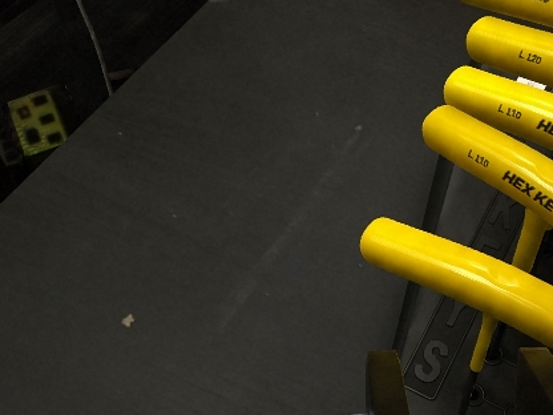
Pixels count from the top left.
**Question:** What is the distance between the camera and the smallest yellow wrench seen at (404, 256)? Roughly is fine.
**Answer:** 18 cm.

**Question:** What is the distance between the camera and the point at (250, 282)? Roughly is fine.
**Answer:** 31 cm.

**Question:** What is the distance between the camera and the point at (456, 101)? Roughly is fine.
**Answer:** 20 cm.

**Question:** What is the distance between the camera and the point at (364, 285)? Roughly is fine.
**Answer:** 30 cm.

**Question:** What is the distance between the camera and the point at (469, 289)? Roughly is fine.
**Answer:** 17 cm.

